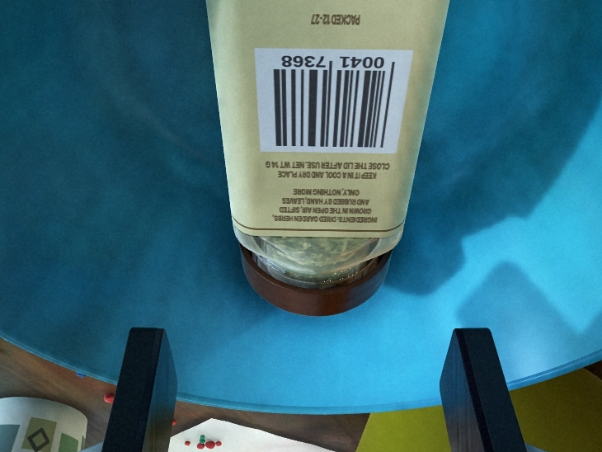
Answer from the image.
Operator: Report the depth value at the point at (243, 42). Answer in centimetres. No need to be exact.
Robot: 11 cm
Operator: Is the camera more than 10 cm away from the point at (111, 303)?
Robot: Yep
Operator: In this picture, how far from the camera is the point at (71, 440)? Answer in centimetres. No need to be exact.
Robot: 35 cm
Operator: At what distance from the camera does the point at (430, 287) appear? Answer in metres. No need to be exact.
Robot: 0.19 m
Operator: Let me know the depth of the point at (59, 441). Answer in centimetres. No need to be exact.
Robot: 35 cm
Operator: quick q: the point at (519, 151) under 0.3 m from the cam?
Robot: Yep
